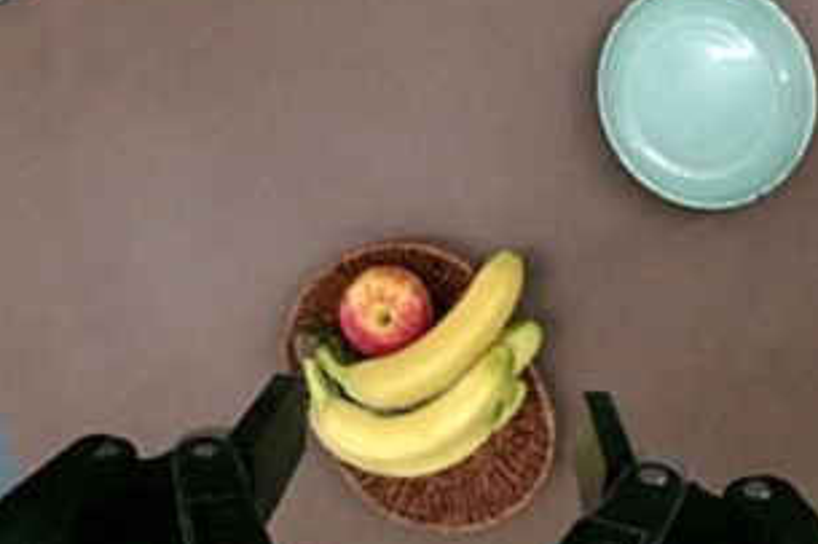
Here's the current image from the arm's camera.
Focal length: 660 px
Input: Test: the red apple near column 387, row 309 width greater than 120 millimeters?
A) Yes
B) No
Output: B)
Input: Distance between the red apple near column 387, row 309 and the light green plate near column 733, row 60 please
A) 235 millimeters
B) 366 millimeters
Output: B)
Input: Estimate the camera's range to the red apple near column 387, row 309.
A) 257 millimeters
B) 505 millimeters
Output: B)
